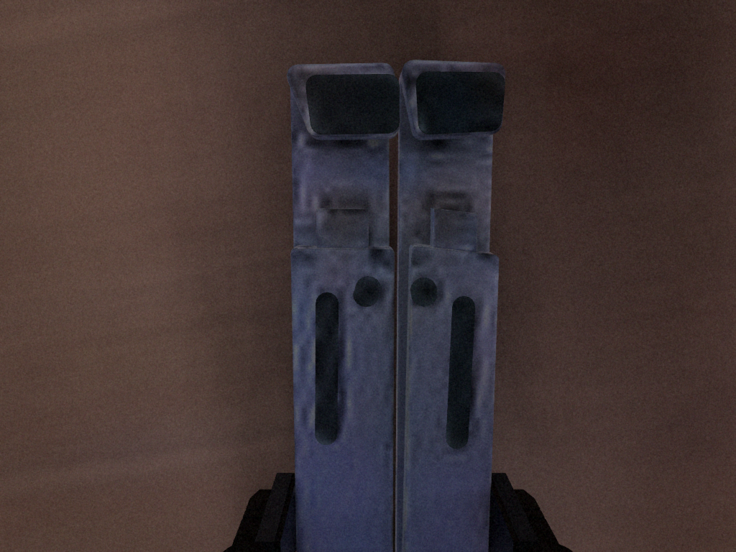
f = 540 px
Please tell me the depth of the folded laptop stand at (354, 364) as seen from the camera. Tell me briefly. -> Roughly 15.7 cm from the viewpoint.
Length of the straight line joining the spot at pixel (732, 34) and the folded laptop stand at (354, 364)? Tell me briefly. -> About 19.9 cm apart.
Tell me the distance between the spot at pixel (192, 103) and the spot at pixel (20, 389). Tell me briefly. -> Approximately 14.2 cm.
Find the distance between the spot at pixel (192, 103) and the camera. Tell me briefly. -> Depth: 21.7 cm.
